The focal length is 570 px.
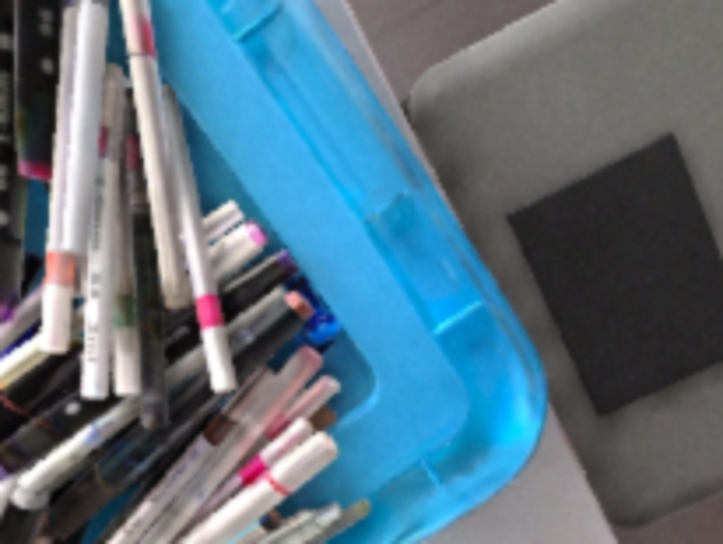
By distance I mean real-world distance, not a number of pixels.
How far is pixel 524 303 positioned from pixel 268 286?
11.52 inches

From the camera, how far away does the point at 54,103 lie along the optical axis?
259 mm

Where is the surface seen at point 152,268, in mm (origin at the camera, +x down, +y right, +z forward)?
(3, -82, 255)

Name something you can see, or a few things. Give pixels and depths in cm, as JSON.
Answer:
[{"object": "white marker", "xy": [149, 82], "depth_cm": 25.8}]

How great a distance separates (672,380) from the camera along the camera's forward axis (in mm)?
459

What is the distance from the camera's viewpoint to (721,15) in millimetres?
449

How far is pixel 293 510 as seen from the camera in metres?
0.275

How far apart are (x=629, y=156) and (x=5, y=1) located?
1.331 feet

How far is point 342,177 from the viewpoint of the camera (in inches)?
10.72

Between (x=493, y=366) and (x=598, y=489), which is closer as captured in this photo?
(x=493, y=366)

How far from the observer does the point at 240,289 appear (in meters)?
0.260

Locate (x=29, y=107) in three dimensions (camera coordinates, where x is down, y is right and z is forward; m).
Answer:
(-0.059, -0.123, 0.255)

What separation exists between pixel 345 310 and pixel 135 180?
0.101m

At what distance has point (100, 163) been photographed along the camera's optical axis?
0.839ft

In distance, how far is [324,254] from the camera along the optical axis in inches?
10.43

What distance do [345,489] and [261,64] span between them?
0.197m
